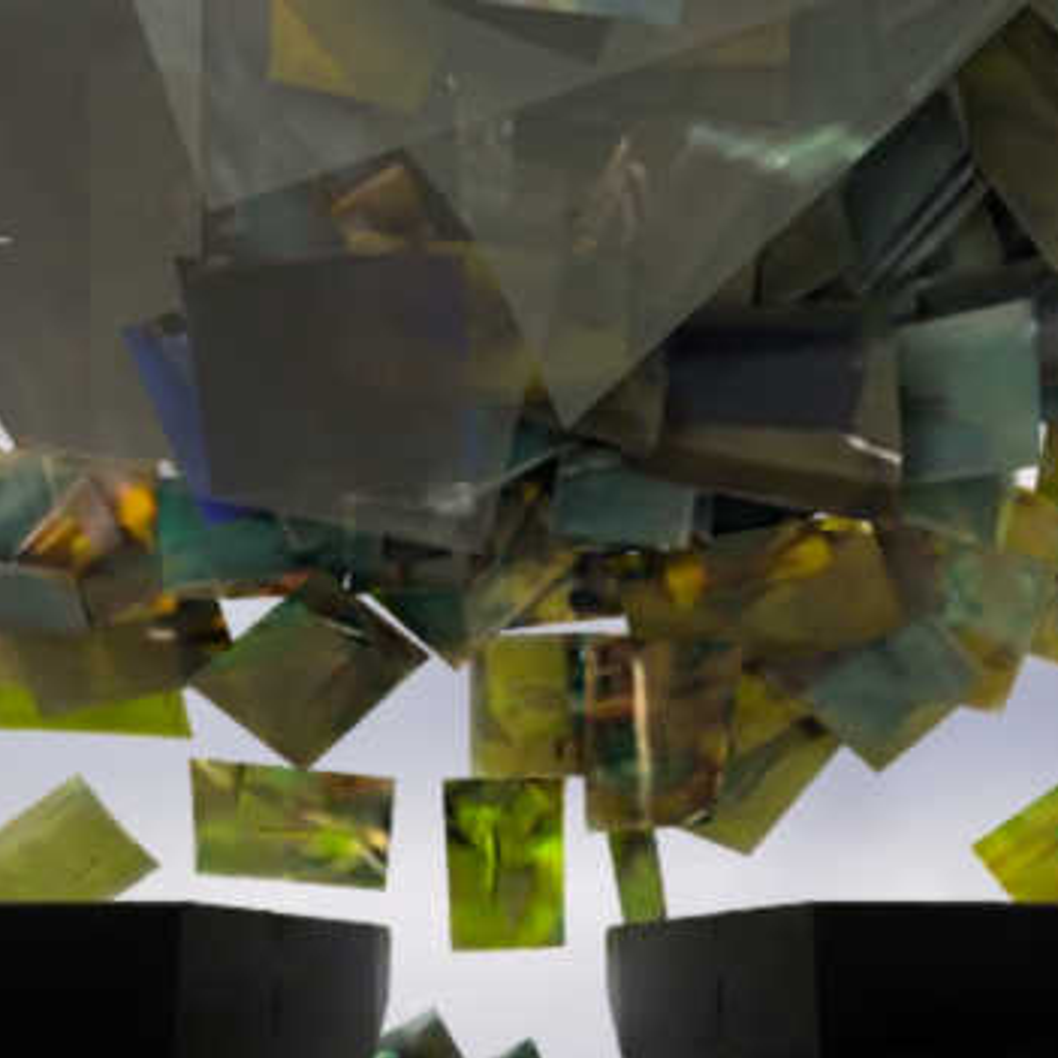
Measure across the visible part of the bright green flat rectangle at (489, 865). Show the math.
Real size ≈ 2.6 cm
Endpoints: (446, 865), (563, 865)
Apparent size = 563 − 446 = 117 px
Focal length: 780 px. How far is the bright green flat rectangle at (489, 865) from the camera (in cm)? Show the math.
Depth = focal length × real size / apparent size = 780 × 2.6 / 117 = 17.3 cm
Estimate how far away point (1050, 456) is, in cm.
14.7
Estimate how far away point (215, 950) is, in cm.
6.6
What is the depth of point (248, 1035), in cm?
7.2
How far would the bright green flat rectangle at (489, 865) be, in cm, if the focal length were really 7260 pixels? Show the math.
Depth = focal length × real size / apparent size = 7260 × 2.6 / 117 = 161.3 cm
